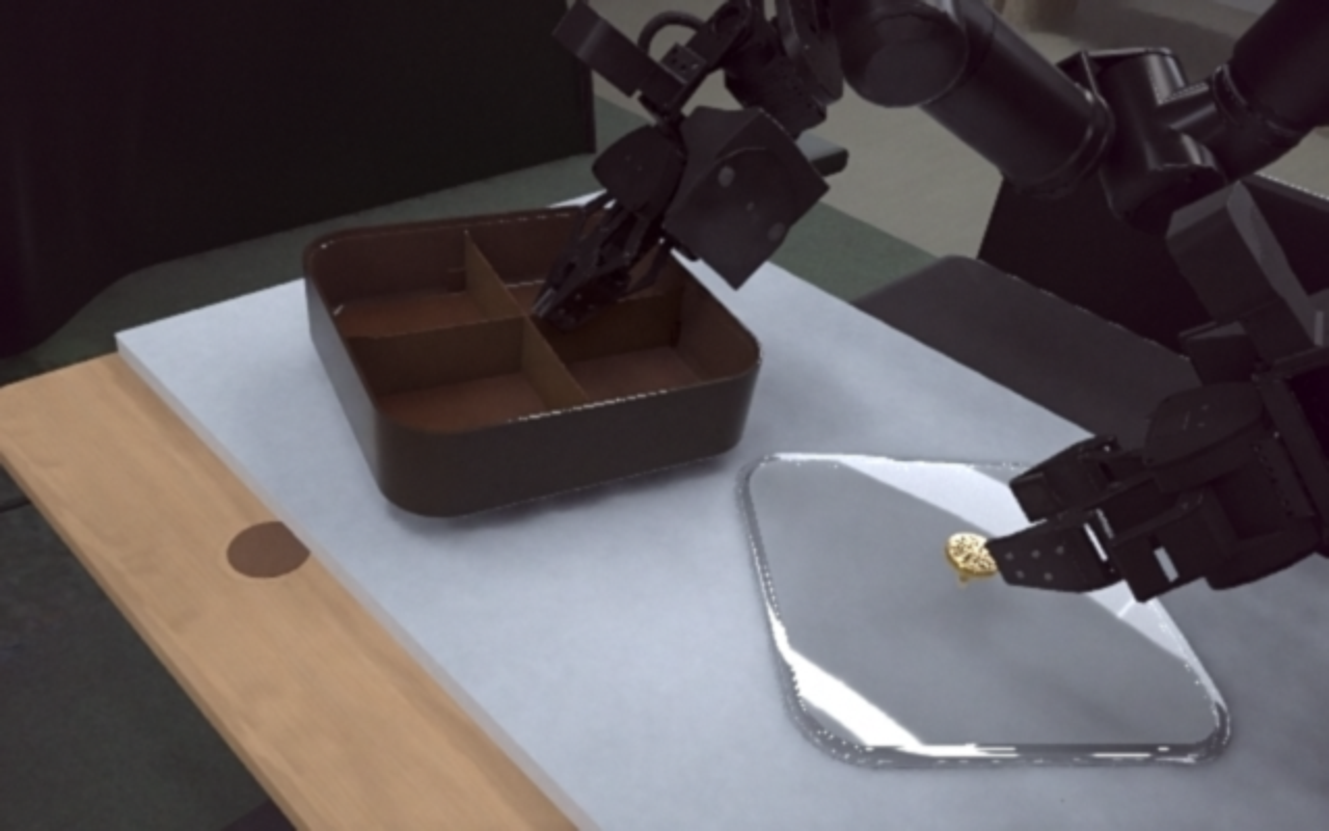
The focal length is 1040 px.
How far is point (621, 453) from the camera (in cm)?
64.5
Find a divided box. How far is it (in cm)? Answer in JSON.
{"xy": [397, 314], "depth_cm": 77.4}
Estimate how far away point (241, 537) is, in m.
0.63
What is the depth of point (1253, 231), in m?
0.44
